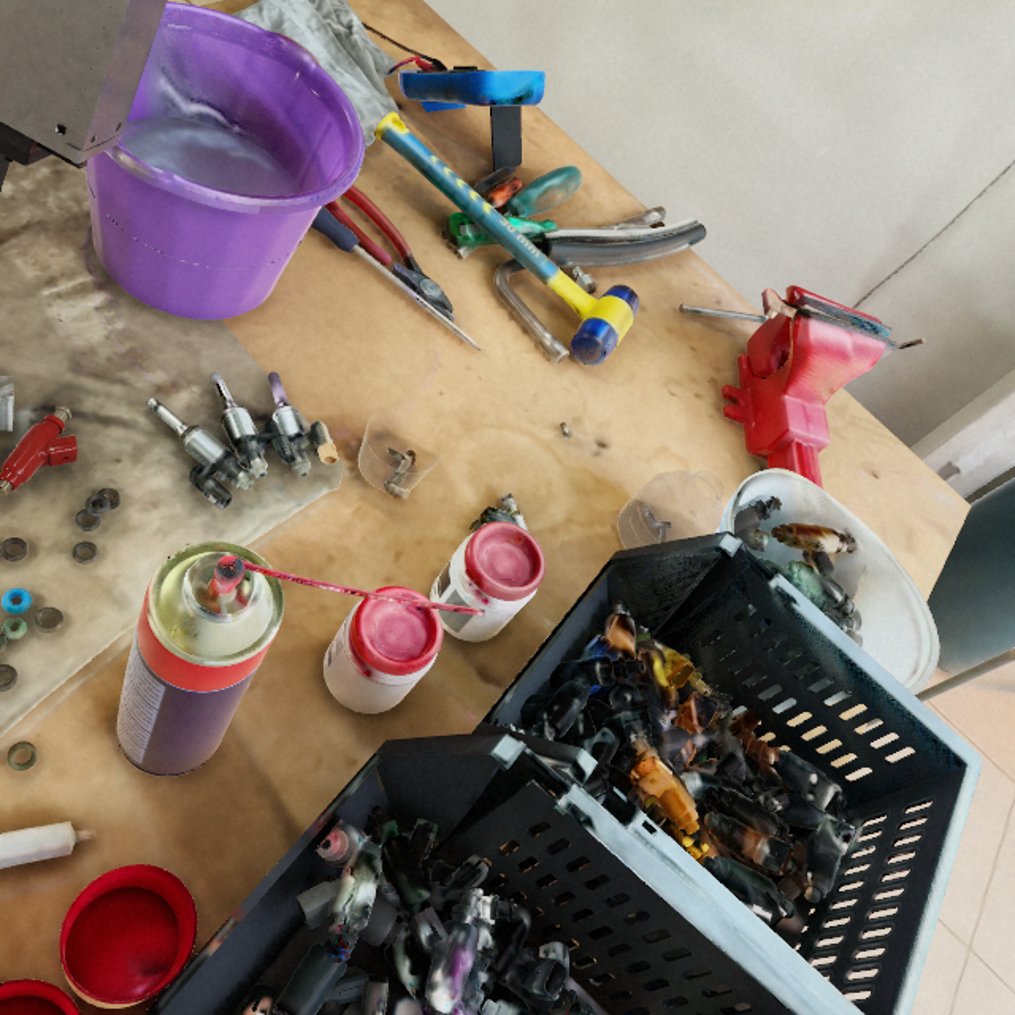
Give me the range from the camera to the syringe. Report lengths in centimeters.
Depth: 42.0 centimetres.
Not the pixel distance, the real one: how far is the purple bucket near <202, 130> from the syringe near <19, 849>? Report lengths in centimeters.
Best guess: 46.9 centimetres.
farther from camera: the purple bucket near <202, 130> or the red fuel injector near <32, 449>?
That would be the purple bucket.
